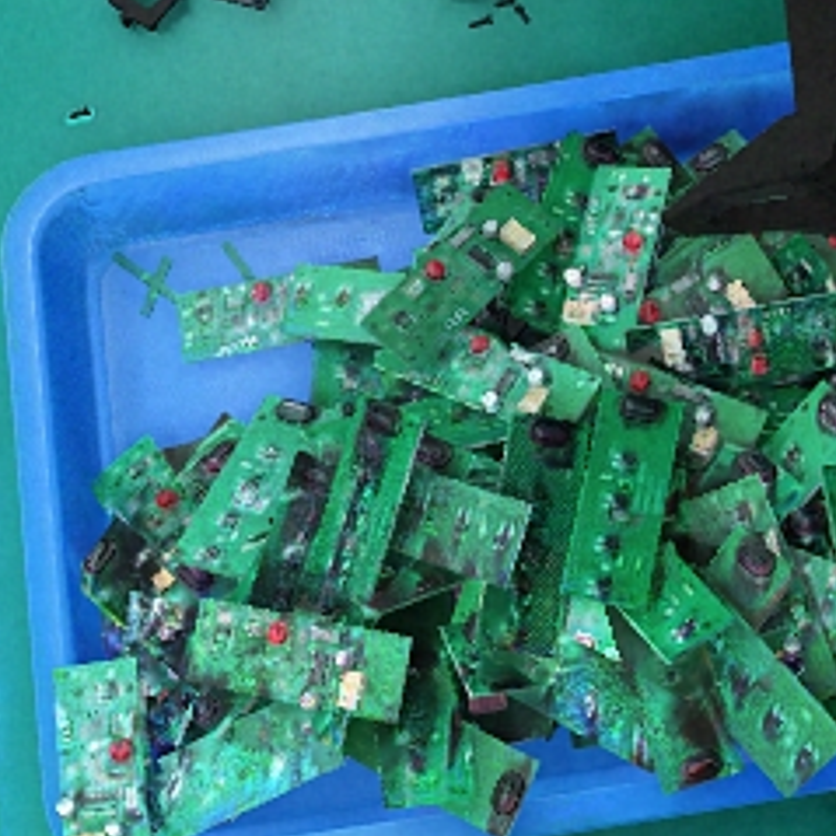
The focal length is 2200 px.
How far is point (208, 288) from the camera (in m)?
0.788
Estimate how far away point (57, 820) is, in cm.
69.1
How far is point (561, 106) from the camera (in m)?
0.773
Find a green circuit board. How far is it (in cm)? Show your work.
Position in the image: (480, 250)
Edge pixels: (388, 347), (533, 202)
Apparent span = √((533 − 388)² + (347 − 202)²) = 205 px
Physical span ≈ 7.3 cm
Distance from the camera = focal length × physical span ÷ apparent span = 2200 × 7.3 ÷ 205 = 78.3 cm
